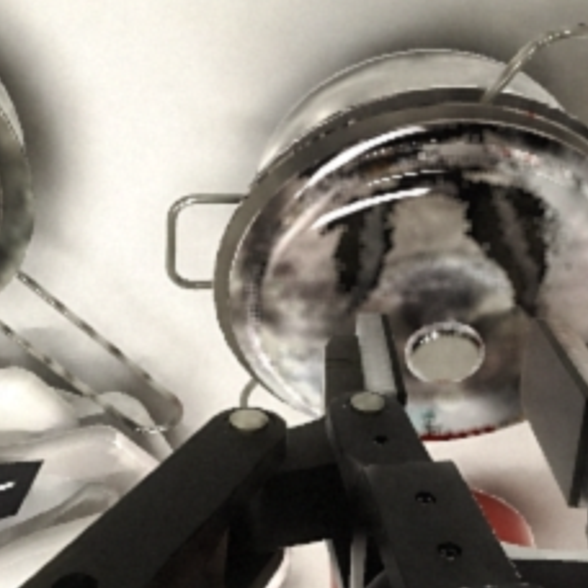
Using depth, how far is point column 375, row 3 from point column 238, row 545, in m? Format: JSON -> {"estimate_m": 0.127}
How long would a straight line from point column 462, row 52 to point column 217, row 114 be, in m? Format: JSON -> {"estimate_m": 0.063}
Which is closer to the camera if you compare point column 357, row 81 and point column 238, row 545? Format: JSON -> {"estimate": "point column 238, row 545"}
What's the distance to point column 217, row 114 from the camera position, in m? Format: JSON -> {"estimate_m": 0.203}
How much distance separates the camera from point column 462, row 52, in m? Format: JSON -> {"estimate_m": 0.185}
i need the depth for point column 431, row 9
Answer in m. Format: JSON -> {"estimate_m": 0.184}
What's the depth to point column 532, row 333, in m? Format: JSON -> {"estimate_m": 0.164}
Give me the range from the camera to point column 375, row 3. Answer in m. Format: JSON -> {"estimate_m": 0.184}
